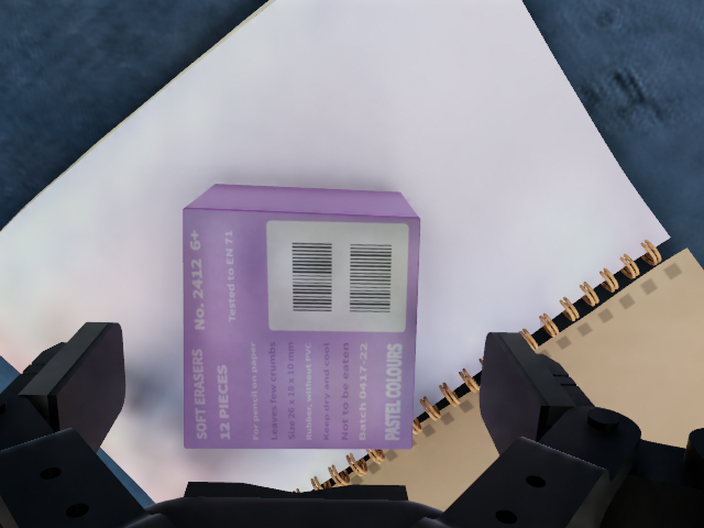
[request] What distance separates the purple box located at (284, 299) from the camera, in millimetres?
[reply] The purple box located at (284, 299) sits about 162 millimetres away.
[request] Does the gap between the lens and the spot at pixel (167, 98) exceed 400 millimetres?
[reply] no
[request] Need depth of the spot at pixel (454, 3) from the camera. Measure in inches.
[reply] It's 7.5 inches away.
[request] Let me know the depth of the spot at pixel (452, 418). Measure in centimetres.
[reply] About 23.3 centimetres.
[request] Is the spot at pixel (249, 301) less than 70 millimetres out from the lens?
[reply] no
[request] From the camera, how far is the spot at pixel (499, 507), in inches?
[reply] I'd estimate 3.0 inches.
